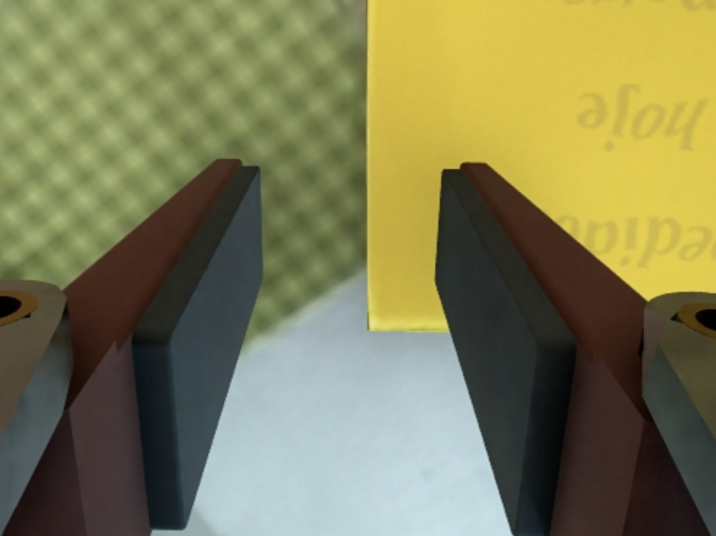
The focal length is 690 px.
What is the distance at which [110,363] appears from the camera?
49 mm

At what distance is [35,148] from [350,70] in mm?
57

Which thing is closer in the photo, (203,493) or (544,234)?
(544,234)

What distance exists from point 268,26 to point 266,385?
0.216 feet

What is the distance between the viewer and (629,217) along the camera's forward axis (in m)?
0.119

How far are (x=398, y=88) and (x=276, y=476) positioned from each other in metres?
0.080

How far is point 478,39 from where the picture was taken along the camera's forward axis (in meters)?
0.110

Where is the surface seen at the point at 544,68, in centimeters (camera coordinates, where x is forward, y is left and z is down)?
(11.1, -3.0, -3.2)

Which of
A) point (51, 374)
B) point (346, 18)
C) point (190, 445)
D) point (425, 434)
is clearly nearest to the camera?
point (51, 374)

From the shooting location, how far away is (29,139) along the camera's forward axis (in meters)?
0.118

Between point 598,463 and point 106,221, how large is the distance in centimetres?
9.9

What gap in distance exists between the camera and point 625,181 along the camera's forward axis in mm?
117

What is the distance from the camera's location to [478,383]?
0.254 ft

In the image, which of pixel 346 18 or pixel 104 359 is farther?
pixel 346 18

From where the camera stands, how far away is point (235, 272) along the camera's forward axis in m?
0.085

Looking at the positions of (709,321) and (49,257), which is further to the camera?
(49,257)

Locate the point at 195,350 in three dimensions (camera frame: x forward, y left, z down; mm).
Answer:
(63, 15, 8)

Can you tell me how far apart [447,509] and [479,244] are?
0.273ft

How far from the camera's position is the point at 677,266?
0.400 feet

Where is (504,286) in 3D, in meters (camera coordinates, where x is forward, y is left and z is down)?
(0.066, -0.014, 0.002)

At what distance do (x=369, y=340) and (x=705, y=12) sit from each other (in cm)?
7.7

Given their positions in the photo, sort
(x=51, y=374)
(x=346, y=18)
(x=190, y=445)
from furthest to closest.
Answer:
(x=346, y=18) → (x=190, y=445) → (x=51, y=374)

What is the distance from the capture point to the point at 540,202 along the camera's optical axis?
0.388ft
